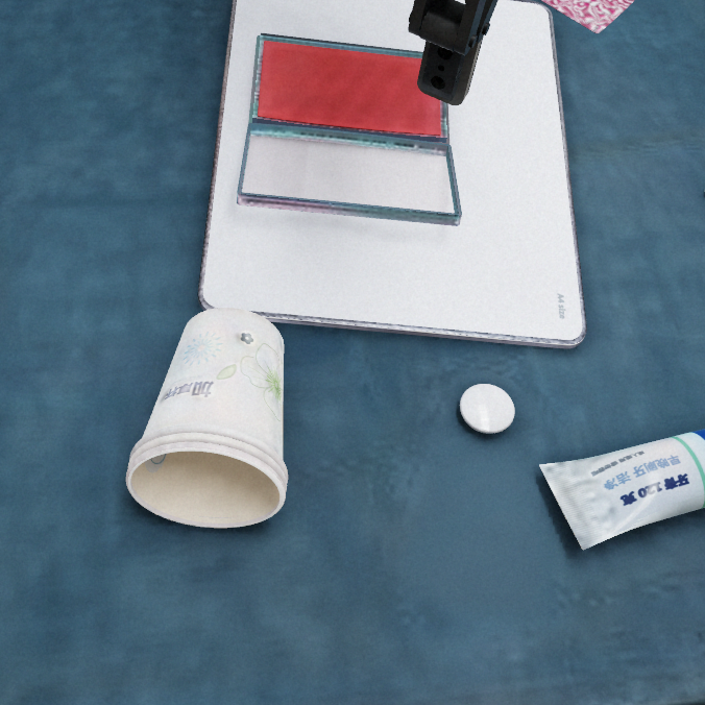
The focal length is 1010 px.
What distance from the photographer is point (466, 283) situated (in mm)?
582

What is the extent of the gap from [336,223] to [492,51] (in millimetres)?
193

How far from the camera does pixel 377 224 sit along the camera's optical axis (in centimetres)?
59.8

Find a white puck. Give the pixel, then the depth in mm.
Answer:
(484, 407), 533 mm

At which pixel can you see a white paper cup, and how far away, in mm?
[226, 363], 472 mm

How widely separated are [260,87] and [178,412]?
26.5 centimetres

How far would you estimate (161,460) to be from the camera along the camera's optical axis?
49.1 centimetres

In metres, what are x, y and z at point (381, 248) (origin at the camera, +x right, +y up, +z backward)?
(0.017, 0.060, -0.588)

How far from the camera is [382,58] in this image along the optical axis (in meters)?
0.661

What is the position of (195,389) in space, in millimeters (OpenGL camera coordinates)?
(-71, -17, -460)

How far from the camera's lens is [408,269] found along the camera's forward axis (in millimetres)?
582

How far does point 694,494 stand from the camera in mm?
502

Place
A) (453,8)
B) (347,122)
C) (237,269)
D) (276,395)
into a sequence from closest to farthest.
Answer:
(453,8) → (276,395) → (237,269) → (347,122)

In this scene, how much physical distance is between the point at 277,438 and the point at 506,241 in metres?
0.213

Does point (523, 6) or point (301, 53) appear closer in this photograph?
point (301, 53)

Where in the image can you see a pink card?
[596, 13]

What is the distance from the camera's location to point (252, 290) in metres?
0.562

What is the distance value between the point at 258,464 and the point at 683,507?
0.712ft

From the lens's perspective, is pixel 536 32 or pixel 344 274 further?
pixel 536 32

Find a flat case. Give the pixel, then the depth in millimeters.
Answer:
[315, 131], 622 millimeters

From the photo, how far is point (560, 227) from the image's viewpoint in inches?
24.14
